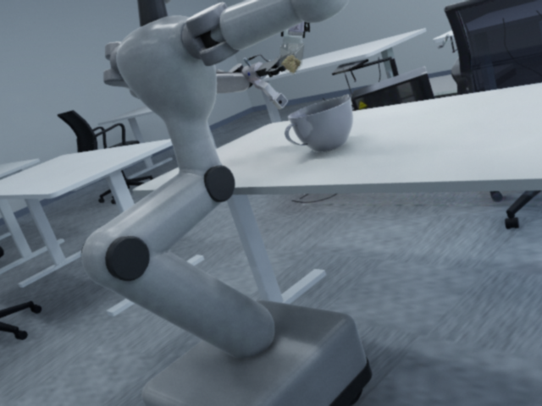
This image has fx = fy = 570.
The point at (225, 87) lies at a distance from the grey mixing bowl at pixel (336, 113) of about 0.47 meters.
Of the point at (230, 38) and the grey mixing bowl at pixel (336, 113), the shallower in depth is the point at (230, 38).
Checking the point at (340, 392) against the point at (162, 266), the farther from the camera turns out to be the point at (340, 392).
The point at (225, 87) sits 2.00 meters from the camera.
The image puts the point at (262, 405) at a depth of 1.50 meters.
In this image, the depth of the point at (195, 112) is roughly 1.55 meters.
